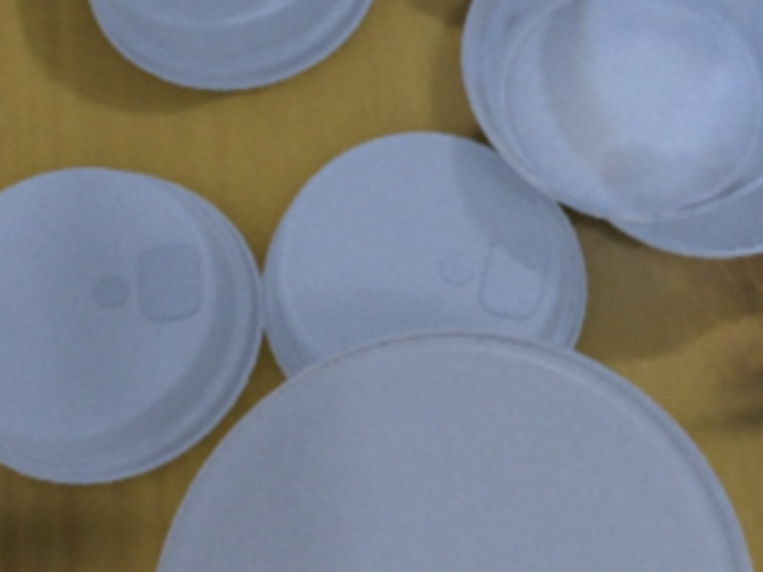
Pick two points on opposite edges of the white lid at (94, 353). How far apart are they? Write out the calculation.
Actual size: about 7.8 cm
Opposite edges: (94, 167), (94, 482)
Size in the image = 482 - 167 = 315 px
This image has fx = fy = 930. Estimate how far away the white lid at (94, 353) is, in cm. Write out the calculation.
Distance from the camera = focal length * actual size / size in the image = 930 * 7.8 / 315 = 23.0 cm
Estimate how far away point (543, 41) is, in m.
0.24
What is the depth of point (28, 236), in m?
0.23
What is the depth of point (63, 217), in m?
0.23
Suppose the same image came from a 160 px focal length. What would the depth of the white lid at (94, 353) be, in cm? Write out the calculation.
Distance from the camera = focal length * actual size / size in the image = 160 * 7.8 / 315 = 4.0 cm
